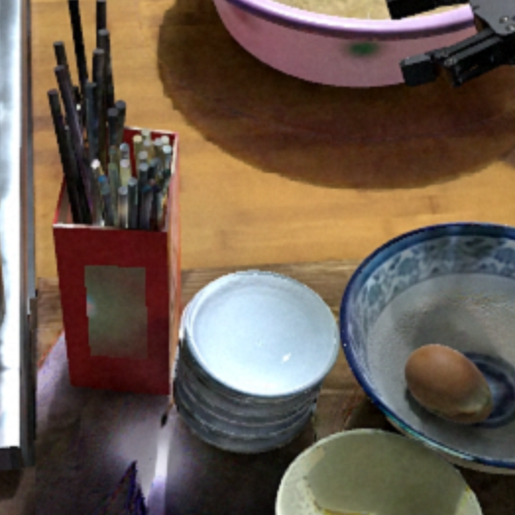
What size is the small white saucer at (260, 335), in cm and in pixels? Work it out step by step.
Real size ≈ 9.7 cm
Edge pixels: (185, 335), (339, 335)
Apparent size = 339 − 185 = 154 px
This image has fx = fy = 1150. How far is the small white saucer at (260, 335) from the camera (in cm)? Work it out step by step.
Distance from the camera = focal length × real size / apparent size = 1150 × 9.7 / 154 = 72.4 cm
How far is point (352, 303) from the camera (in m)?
0.767
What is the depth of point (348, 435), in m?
0.701
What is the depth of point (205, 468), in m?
0.756
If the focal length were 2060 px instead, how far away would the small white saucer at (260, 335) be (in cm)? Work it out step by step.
Distance from the camera = focal length × real size / apparent size = 2060 × 9.7 / 154 = 129.8 cm
